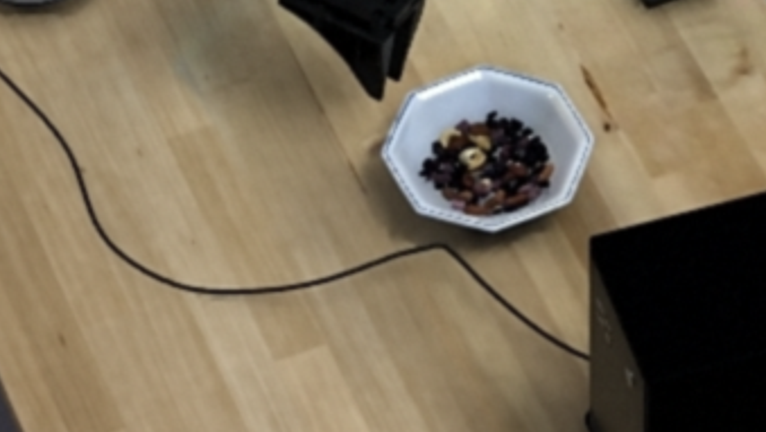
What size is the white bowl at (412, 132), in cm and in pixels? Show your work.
Real size ~ 16.8 cm
Opposite edges: (393, 123), (582, 174)
Size in pixels = sqrt((582 - 393)**2 + (174 - 123)**2) = 196 px
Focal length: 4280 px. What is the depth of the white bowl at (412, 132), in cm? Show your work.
Distance from the camera = focal length * real size / size in pixels = 4280 * 16.8 / 196 = 366.9 cm
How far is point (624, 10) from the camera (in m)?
3.73
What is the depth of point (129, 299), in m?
3.54
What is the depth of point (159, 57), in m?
3.71
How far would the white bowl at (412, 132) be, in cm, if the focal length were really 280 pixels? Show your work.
Distance from the camera = focal length * real size / size in pixels = 280 * 16.8 / 196 = 24.0 cm
